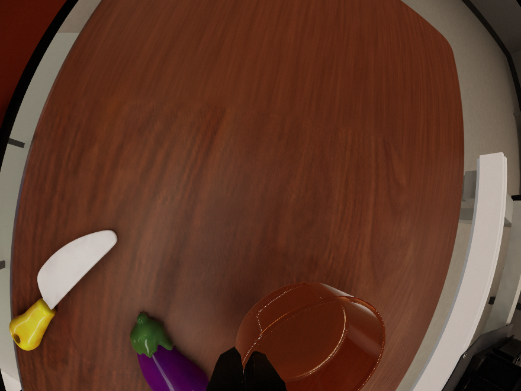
required fingertip move to reach the yellow-handled knife: left by 12.0 cm / up by 3.7 cm / forward by 1.9 cm
required vertical TCP shift to the purple eggplant, wrist frame: down by 2.6 cm
the purple eggplant left-right offset from the jaws: left by 3.6 cm
gripper advance needed to reach the purple eggplant: 1.7 cm
